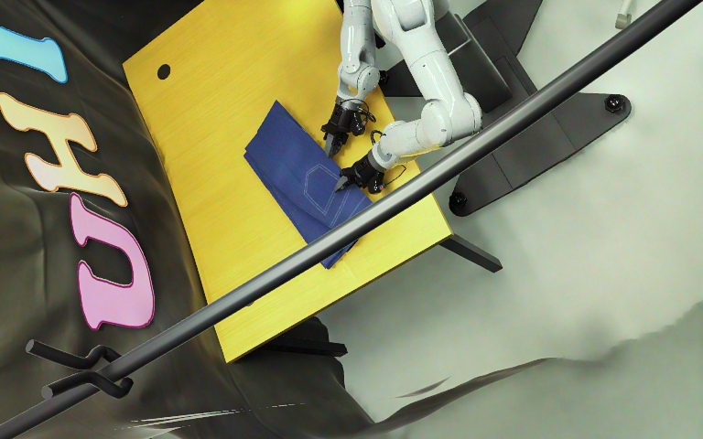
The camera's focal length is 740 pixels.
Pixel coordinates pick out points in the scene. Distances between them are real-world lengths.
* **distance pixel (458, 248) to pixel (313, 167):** 0.51 metres.
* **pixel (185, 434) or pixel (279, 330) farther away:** Pixel (279, 330).
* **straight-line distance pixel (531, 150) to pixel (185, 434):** 1.58 metres.
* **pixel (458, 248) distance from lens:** 2.29 metres.
